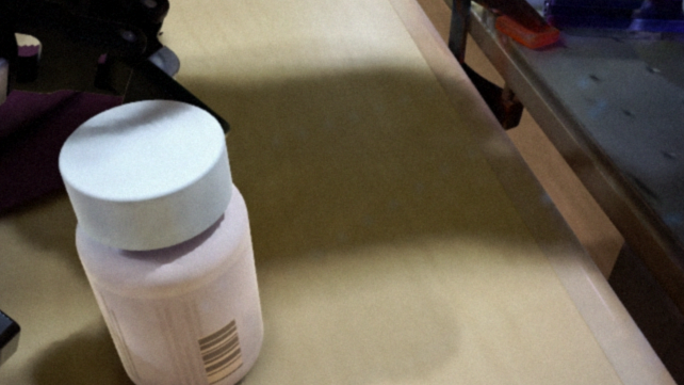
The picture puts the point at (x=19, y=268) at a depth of 26.4cm.
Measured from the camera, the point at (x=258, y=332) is 22.4cm away.
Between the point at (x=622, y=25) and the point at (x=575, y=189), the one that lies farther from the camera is the point at (x=575, y=189).
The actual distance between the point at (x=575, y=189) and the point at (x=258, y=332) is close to 134.1cm.
